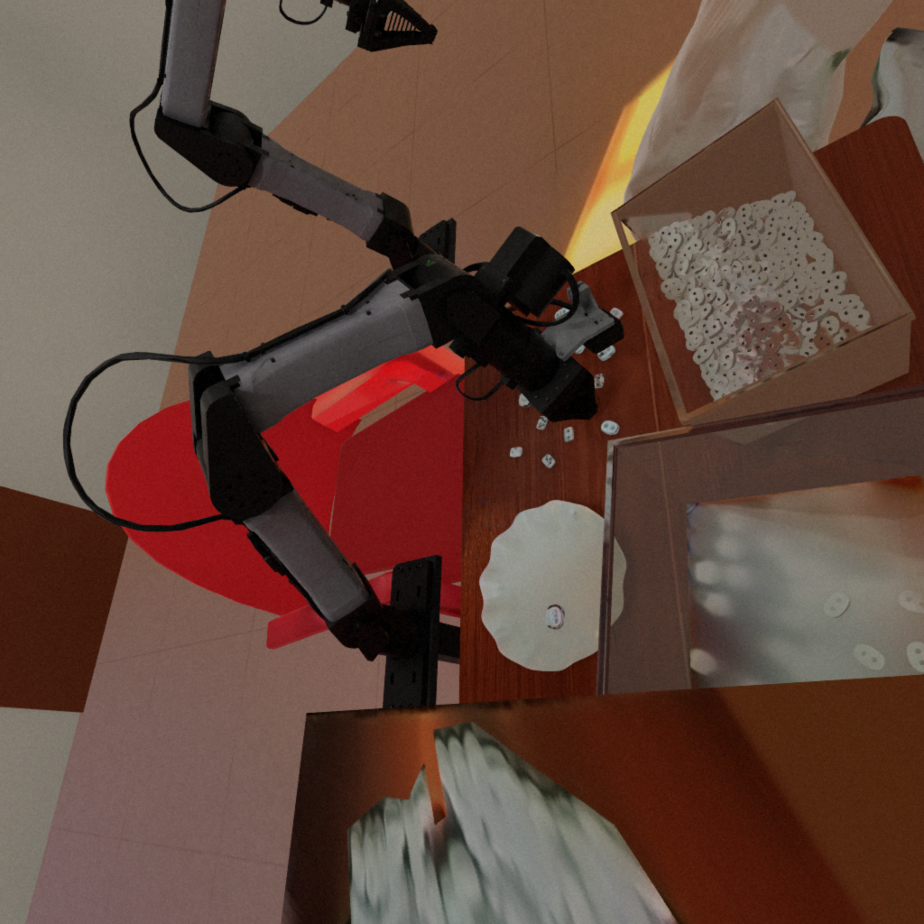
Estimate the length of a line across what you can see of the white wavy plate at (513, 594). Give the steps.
True size ≈ 18.7 cm
Edge pixels: (536, 670), (544, 505)
Size in pixels = sqrt((544 - 536)^2 + (670 - 505)^2) = 165 px
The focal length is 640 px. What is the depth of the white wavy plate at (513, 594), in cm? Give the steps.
Distance = focal length * true size / size in pixels = 640 * 18.7 / 165 = 72.5 cm
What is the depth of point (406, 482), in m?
1.188
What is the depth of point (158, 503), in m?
1.152
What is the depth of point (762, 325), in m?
0.644
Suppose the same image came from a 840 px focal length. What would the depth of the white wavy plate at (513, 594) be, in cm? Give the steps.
Distance = focal length * true size / size in pixels = 840 * 18.7 / 165 = 95.2 cm
